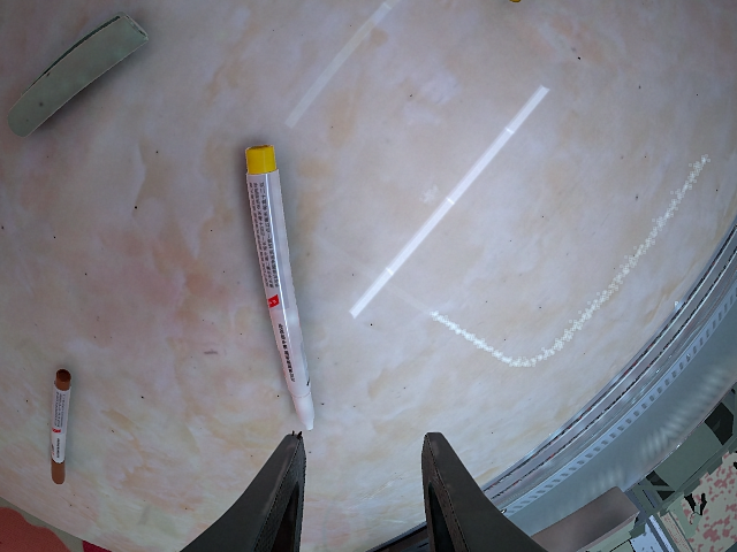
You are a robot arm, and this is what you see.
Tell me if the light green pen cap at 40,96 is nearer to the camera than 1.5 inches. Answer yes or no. No.
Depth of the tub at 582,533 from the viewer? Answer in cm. It's roughly 36.2 centimetres from the lens.
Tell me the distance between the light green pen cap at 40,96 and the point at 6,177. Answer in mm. I'd say 49 millimetres.
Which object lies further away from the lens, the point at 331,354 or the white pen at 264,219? The point at 331,354 is deeper.
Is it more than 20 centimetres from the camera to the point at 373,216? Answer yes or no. No.
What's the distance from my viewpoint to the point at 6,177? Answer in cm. That's 8.0 centimetres.
